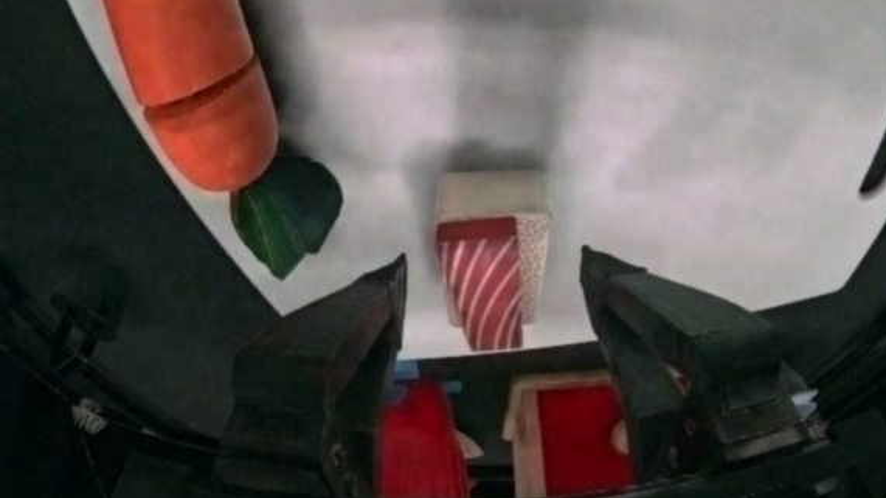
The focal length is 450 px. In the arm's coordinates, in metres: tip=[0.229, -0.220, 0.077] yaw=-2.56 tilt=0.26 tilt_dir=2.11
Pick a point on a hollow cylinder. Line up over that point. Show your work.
Hollow cylinder: pixel (96, 298)
Where the gripper would land: (493, 244)
Gap right in the image: about -0.238 m
Gap up in the image: about -0.059 m
Image right, in the arm's axes = (cos(yaw), sin(yaw)) = (cos(-2.56), sin(-2.56)) = (-0.836, -0.549)
Image up, in the arm's axes = (-sin(yaw), cos(yaw)) = (0.549, -0.836)
Move = gap right * image right + gap up * image up = -0.238 * (-0.836, -0.549) + (-0.059) * (0.549, -0.836) = (0.167, 0.180) m
New position = tip + move = (0.229, -0.220) + (0.167, 0.180) = (0.396, -0.040) m
Distance to move = sqrt(0.167^2 + 0.180^2) = 0.246 m
Lined up to begin with (within 0.02 m)? 0.246 >= 0.02, so no
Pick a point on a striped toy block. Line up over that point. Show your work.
Striped toy block: pixel (512, 188)
Where the gripper would land: (493, 244)
Gap right in the image: about 0.006 m
Gap up in the image: about 0.015 m
Image right, in the arm's axes = (cos(yaw), sin(yaw)) = (cos(-2.56), sin(-2.56)) = (-0.836, -0.549)
Image up, in the arm's axes = (-sin(yaw), cos(yaw)) = (0.549, -0.836)
Move = gap right * image right + gap up * image up = 0.006 * (-0.836, -0.549) + 0.015 * (0.549, -0.836) = (0.003, -0.016) m
New position = tip + move = (0.229, -0.220) + (0.003, -0.016) = (0.232, -0.236) m
Distance to move = sqrt(0.003^2 + (-0.016)^2) = 0.016 m
Lined up to begin with (within 0.02 m)? 0.016 < 0.02, so yes
